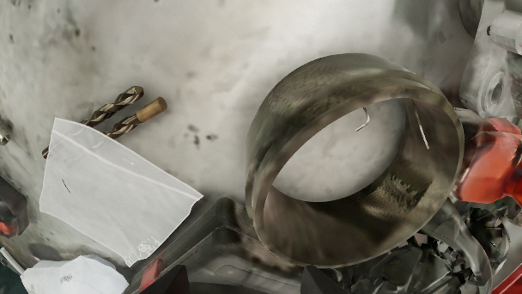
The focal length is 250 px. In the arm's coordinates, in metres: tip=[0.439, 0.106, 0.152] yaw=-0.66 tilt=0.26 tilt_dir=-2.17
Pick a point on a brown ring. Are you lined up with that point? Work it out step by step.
Brown ring: at (289, 226)
Spot straight below the gripper: (243, 147)
Gap right in the picture ~ 0.026 m
Gap up in the picture ~ -0.034 m
Picture right, in the arm's axes = (cos(yaw), sin(yaw)) = (cos(-0.66), sin(-0.66)) = (0.790, -0.613)
Picture up, in the arm's axes = (-sin(yaw), cos(yaw)) = (0.613, 0.790)
Move = gap right * picture right + gap up * picture up = 0.026 * (0.790, -0.613) + (-0.034) * (0.613, 0.790) = (0.000, -0.043) m
Goal = tip + move = (0.439, 0.106) + (0.000, -0.043) = (0.439, 0.063) m
Length of the move = sqrt(0.000**2 + (-0.043)**2) = 0.043 m
Lined up (within 0.02 m)? 0.043 >= 0.02, so no
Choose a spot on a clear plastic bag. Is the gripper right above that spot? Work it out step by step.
Clear plastic bag: at (99, 183)
Spot straight below the gripper: (243, 147)
Gap right in the picture ~ -0.106 m
Gap up in the picture ~ -0.029 m
Picture right, in the arm's axes = (cos(yaw), sin(yaw)) = (cos(-0.66), sin(-0.66)) = (0.790, -0.613)
Picture up, in the arm's axes = (-sin(yaw), cos(yaw)) = (0.613, 0.790)
Move = gap right * picture right + gap up * picture up = -0.106 * (0.790, -0.613) + (-0.029) * (0.613, 0.790) = (-0.102, 0.042) m
Goal = tip + move = (0.439, 0.106) + (-0.102, 0.042) = (0.337, 0.148) m
Length of the move = sqrt((-0.102)**2 + 0.042**2) = 0.110 m
Lined up (within 0.02 m)? 0.110 >= 0.02, so no
